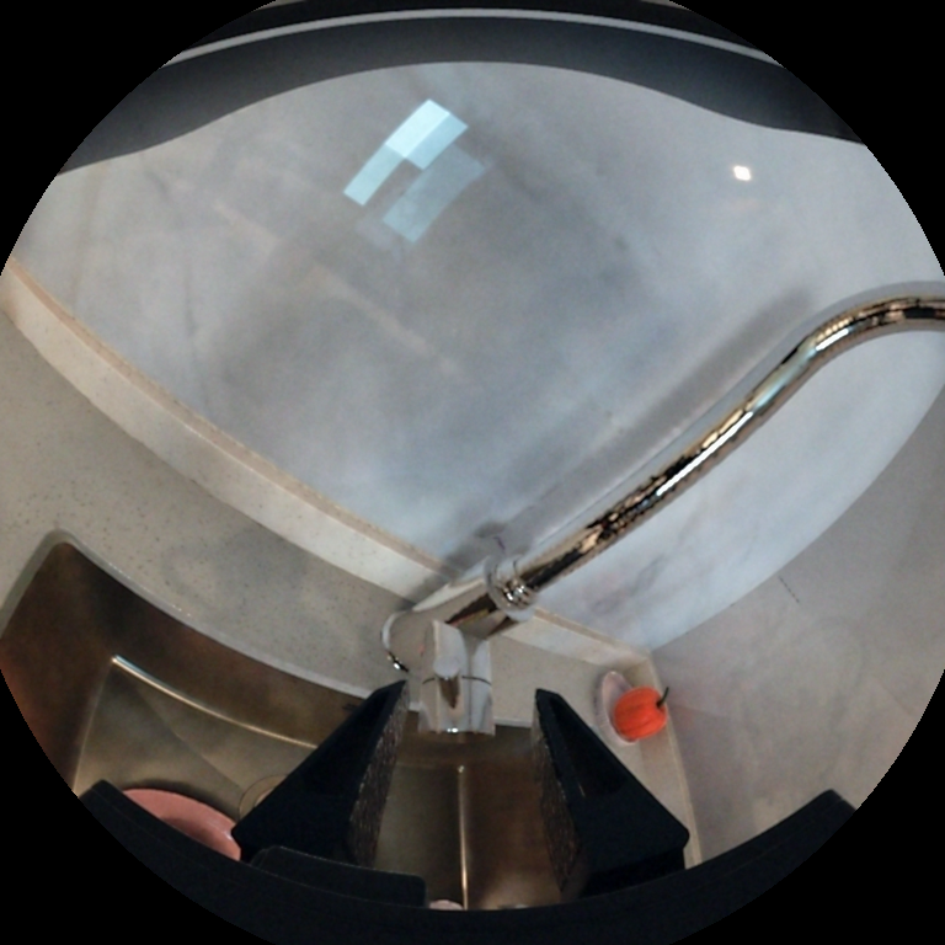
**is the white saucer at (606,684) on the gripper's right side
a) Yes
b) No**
a

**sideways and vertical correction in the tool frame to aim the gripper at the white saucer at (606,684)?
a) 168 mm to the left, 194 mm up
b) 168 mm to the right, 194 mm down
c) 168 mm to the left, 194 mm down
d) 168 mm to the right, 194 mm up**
b

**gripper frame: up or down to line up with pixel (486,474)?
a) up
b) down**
a

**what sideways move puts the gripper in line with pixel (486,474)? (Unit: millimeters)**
10 mm to the right

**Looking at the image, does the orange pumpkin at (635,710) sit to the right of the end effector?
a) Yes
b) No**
a

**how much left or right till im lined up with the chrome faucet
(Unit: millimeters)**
9 mm to the left

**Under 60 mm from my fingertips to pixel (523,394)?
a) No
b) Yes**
a

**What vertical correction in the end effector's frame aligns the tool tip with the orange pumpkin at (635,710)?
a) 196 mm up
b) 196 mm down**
b

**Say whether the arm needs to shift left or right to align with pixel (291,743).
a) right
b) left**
b

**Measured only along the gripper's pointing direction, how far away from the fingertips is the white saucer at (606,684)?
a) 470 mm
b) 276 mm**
b

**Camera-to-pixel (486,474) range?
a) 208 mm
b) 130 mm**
a

